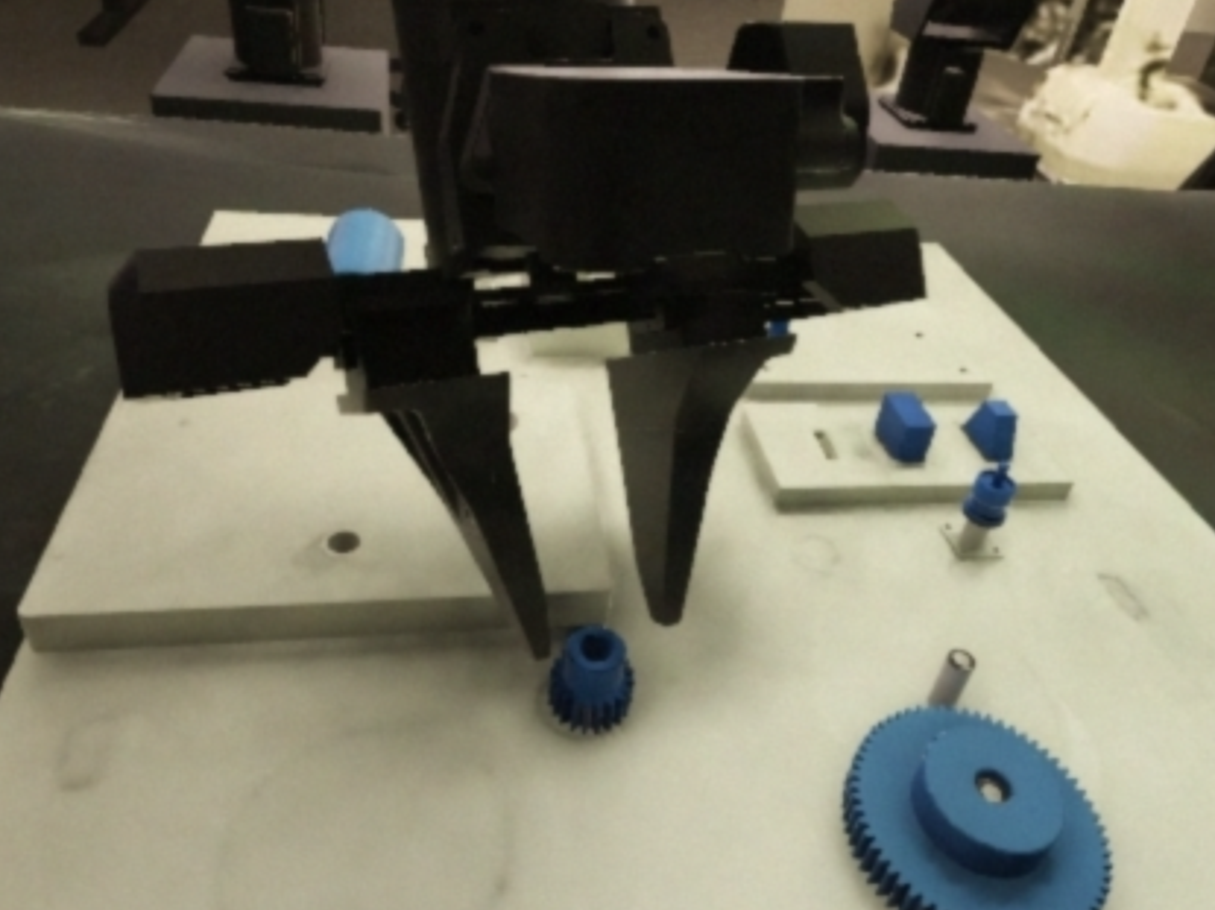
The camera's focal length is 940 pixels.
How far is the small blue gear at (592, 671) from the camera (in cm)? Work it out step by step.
Real span ~ 2.7 cm
Opposite edges: (584, 733), (599, 626)
Span in pixels = sqrt((599 - 584)**2 + (733 - 626)**2) = 108 px
Distance from the camera = focal length * real span / span in pixels = 940 * 2.7 / 108 = 23.5 cm
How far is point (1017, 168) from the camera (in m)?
0.746
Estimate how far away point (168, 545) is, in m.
0.257
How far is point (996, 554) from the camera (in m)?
0.319
